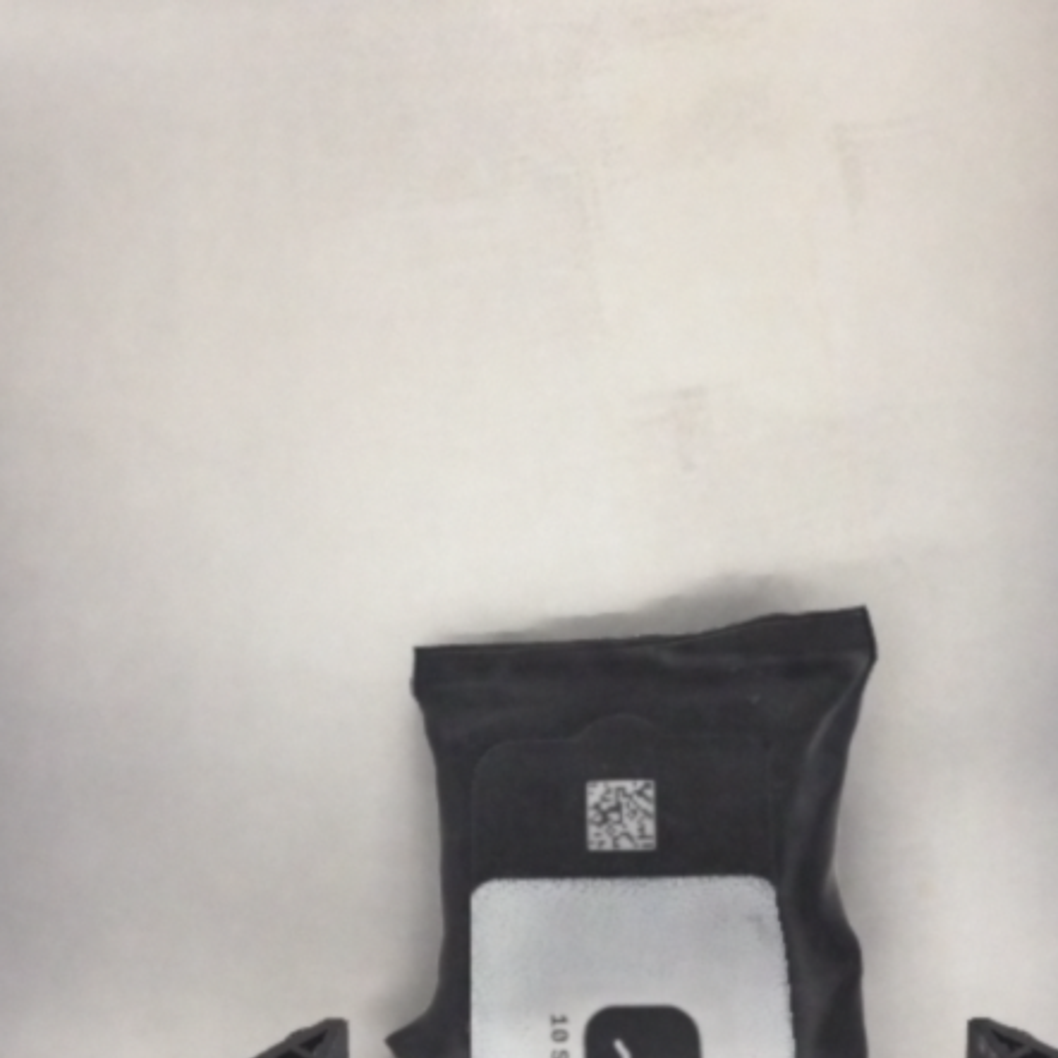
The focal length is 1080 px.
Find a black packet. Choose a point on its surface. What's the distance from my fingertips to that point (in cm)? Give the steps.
Where the fingertips would meet: pixel (650, 1038), depth ≈ 17.2 cm
Black packet: pixel (669, 982), depth ≈ 18.3 cm
Forward = object depth - fingertip depth = 18.3 - 17.2 = 1.1 cm
Right of the fingertips ≈ 0.4 cm
Down from the fingertips ≈ -0.5 cm
Total distance = sqrt(forward^2 + right^2 + down^2) = sqrt(1.1^2 + 0.4^2 + (-0.5)^2) = 1.3 cm
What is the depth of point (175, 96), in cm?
22.1
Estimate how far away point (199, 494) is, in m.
0.213
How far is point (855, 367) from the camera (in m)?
0.216
